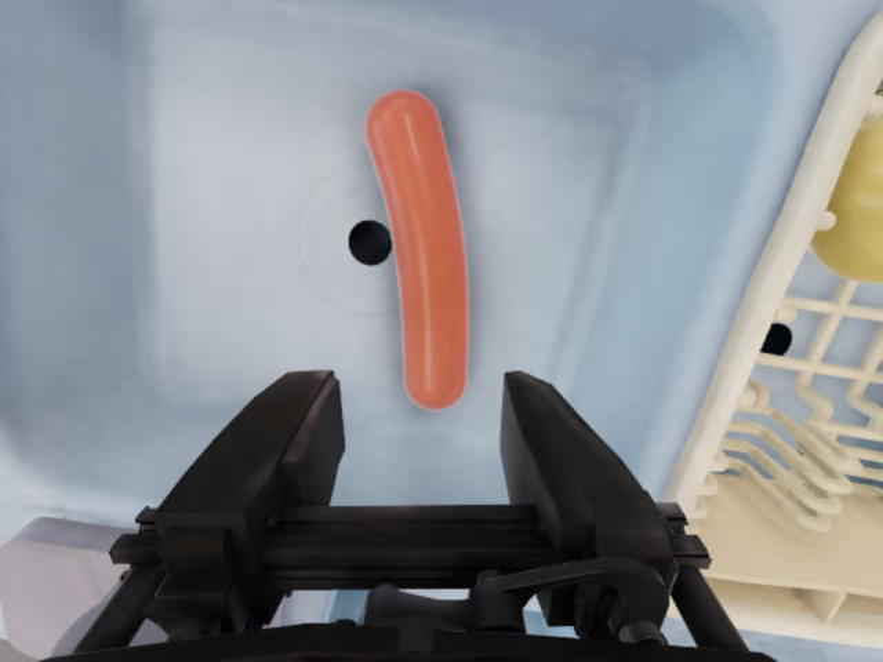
Check the length of the red toy food. Approximately 109 millimeters.
open gripper how much for the red toy food? I'd estimate 25 millimeters.
Quick one: depth of the yellow dish rack? 145 millimeters.
